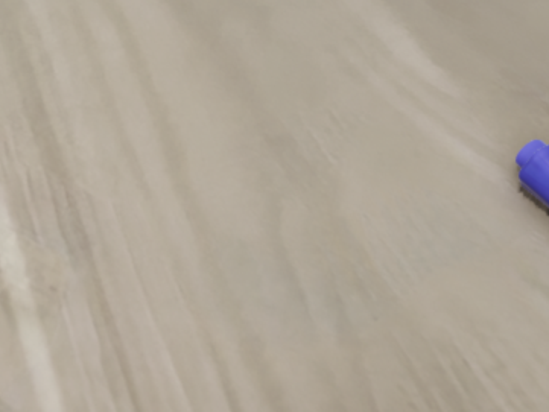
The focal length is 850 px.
(1) Which is at a greater distance from the camera, pixel (242, 114) or pixel (193, 326)?
Solution: pixel (242, 114)
(2) distance from camera to pixel (417, 44)?
Solution: 335 millimeters
(3) Work out how far pixel (542, 102) is from pixel (242, 114).
Solution: 110 millimeters
